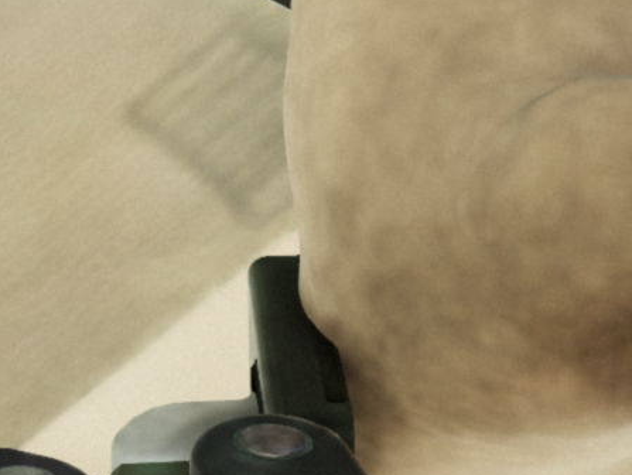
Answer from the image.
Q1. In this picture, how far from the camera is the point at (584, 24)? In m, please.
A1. 0.128 m

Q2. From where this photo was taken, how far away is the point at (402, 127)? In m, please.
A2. 0.133 m

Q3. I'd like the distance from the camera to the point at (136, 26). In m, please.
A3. 0.437 m

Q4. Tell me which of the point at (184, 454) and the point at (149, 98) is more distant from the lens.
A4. The point at (149, 98)

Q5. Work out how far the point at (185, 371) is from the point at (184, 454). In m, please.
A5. 0.206 m

